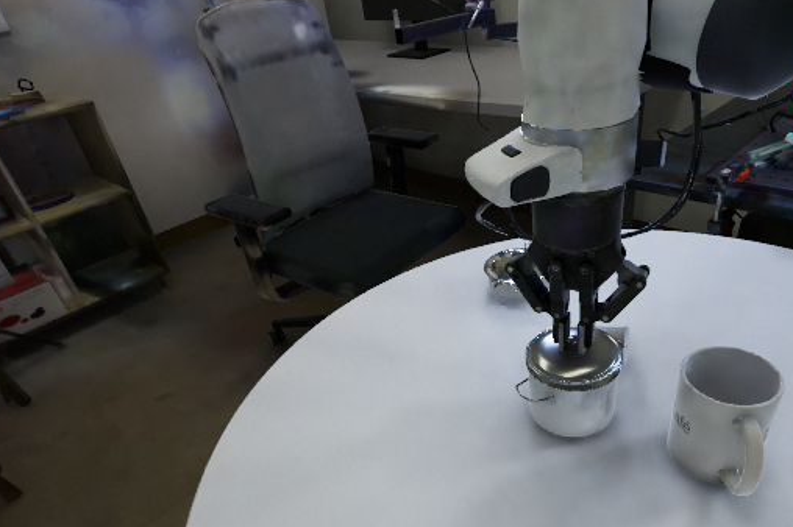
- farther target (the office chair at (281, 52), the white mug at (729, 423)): The office chair
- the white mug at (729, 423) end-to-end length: 0.123 m
